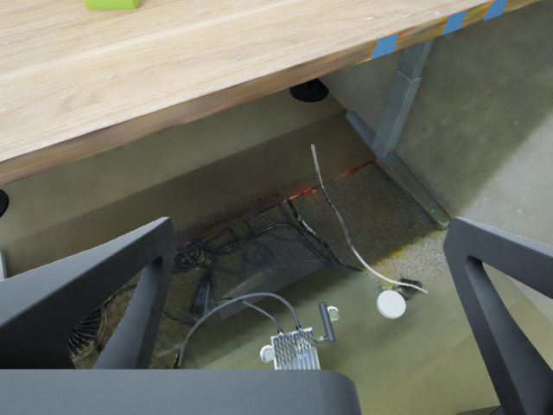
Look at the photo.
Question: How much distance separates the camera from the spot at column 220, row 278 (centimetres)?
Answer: 112.2 cm

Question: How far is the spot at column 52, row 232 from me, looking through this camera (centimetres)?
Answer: 123.2 cm

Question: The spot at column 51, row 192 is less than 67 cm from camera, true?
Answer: nope

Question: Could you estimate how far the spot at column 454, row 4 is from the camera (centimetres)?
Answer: 38.8 cm

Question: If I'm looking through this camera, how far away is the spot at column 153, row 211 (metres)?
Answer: 1.281 m

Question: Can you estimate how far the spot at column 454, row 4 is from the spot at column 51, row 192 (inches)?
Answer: 57.3 in

